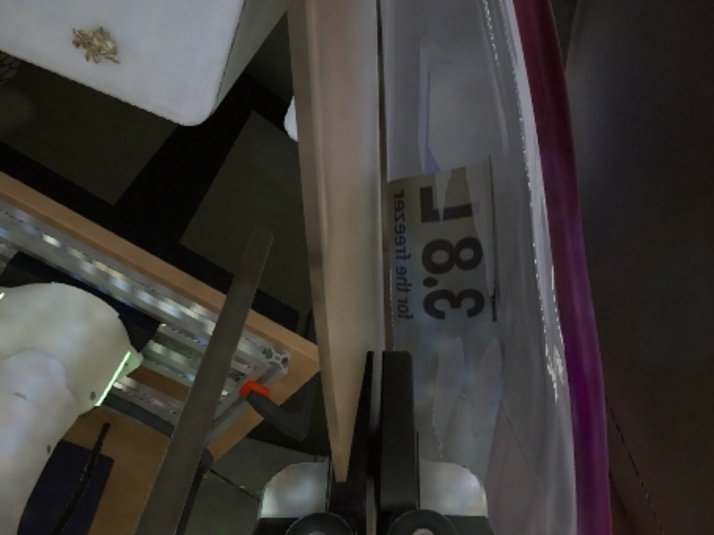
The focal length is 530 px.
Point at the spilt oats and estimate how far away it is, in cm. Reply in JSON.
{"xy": [99, 35], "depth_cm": 41.0}
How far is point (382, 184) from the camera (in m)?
0.305
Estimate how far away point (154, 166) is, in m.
0.836
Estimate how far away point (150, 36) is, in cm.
41.4
